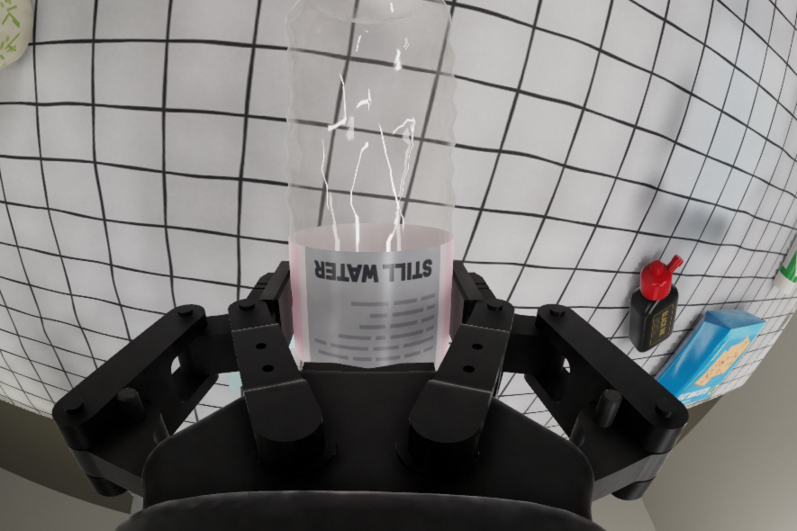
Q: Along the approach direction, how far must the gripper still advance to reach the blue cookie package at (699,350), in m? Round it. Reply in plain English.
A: In the pointing direction, the distance still to close between the jaws and the blue cookie package at (699,350) is 0.13m.
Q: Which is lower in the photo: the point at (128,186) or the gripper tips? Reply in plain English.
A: In the photo, the gripper tips appear lower than the point at (128,186).
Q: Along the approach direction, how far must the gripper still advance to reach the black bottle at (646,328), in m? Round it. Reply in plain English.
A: In the pointing direction, the distance still to close between the jaws and the black bottle at (646,328) is 0.10m.
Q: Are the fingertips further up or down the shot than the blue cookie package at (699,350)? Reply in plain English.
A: The fingertips are further up in the shot.
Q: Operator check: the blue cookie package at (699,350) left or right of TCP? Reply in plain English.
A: Relative to the gripper, the blue cookie package at (699,350) is on the right.
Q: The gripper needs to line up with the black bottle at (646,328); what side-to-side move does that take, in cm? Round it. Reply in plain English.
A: The lateral offset of the black bottle at (646,328) from the gripper fingertips is 24cm to the right.
